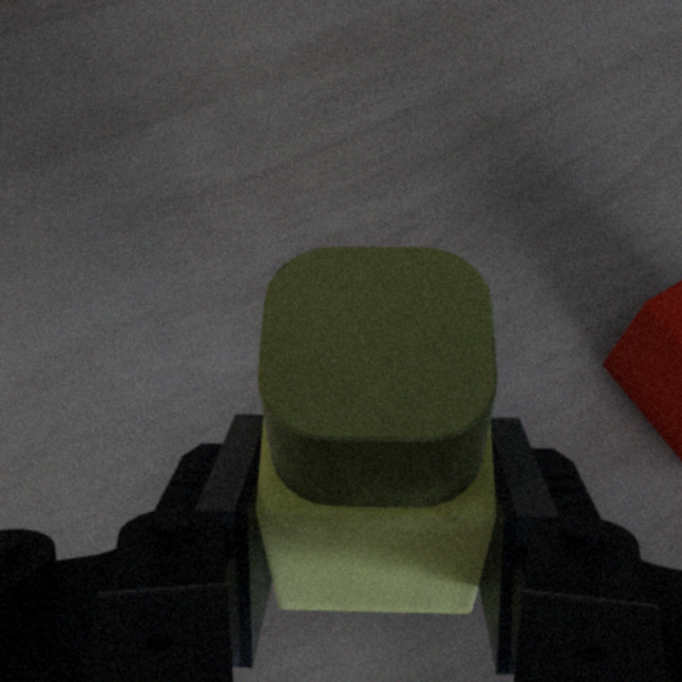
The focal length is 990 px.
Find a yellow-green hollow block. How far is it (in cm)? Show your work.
Pixel: (394, 379)
Edge pixels: (262, 428), (491, 430)
Apparent span = √((491 - 262)² + (430 - 428)²) = 229 px
Real span ≈ 2.7 cm
Depth = focal length × real span / apparent span = 990 × 2.7 / 229 = 11.7 cm
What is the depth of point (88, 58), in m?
0.266
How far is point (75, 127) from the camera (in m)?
0.255
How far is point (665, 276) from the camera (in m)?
0.244
